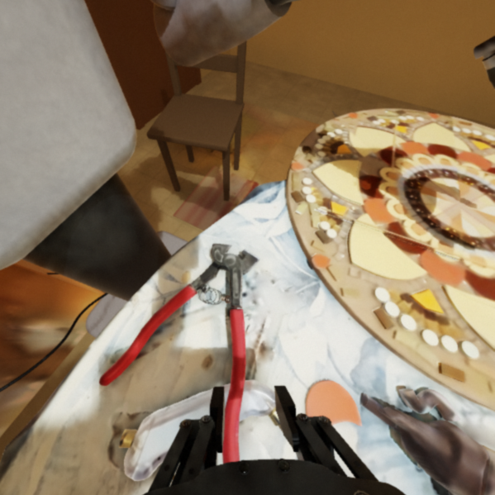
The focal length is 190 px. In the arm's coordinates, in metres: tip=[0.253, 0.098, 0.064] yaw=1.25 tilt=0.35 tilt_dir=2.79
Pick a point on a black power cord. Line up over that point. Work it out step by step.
Black power cord: at (40, 362)
Going straight down, the gripper lands at: (244, 384)
Error right in the image ≈ -0.363 m
Error up in the image ≈ 0.002 m
Image right, in the arm's axes = (cos(yaw), sin(yaw)) = (cos(1.25), sin(1.25)) = (0.315, 0.949)
Image up, in the arm's axes = (-sin(yaw), cos(yaw)) = (-0.949, 0.315)
Move = error right * image right + error up * image up = -0.363 * (0.315, 0.949) + 0.002 * (-0.949, 0.315) = (-0.116, -0.344) m
Target = tip + move = (0.253, 0.098) + (-0.116, -0.344) = (0.137, -0.246) m
Length of the move = sqrt((-0.116)^2 + (-0.344)^2) = 0.363 m
Already lined up (within 0.02 m)? 0.363 >= 0.02, so no
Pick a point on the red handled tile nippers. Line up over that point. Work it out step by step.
Red handled tile nippers: at (162, 314)
Going straight down, the gripper lands at: (244, 384)
Error right in the image ≈ -0.087 m
Error up in the image ≈ 0.061 m
Image right, in the arm's axes = (cos(yaw), sin(yaw)) = (cos(1.25), sin(1.25)) = (0.315, 0.949)
Image up, in the arm's axes = (-sin(yaw), cos(yaw)) = (-0.949, 0.315)
Move = error right * image right + error up * image up = -0.087 * (0.315, 0.949) + 0.061 * (-0.949, 0.315) = (-0.085, -0.063) m
Target = tip + move = (0.253, 0.098) + (-0.085, -0.063) = (0.168, 0.035) m
Length of the move = sqrt((-0.085)^2 + (-0.063)^2) = 0.106 m
Already lined up (within 0.02 m)? 0.106 >= 0.02, so no
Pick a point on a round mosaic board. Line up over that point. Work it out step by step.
Round mosaic board: at (441, 200)
Going straight down, the gripper lands at: (244, 384)
Error right in the image ≈ 0.315 m
Error up in the image ≈ 0.226 m
Image right, in the arm's axes = (cos(yaw), sin(yaw)) = (cos(1.25), sin(1.25)) = (0.315, 0.949)
Image up, in the arm's axes = (-sin(yaw), cos(yaw)) = (-0.949, 0.315)
Move = error right * image right + error up * image up = 0.315 * (0.315, 0.949) + 0.226 * (-0.949, 0.315) = (-0.115, 0.370) m
Target = tip + move = (0.253, 0.098) + (-0.115, 0.370) = (0.138, 0.468) m
Length of the move = sqrt((-0.115)^2 + 0.370^2) = 0.387 m
Already lined up (within 0.02 m)? 0.387 >= 0.02, so no
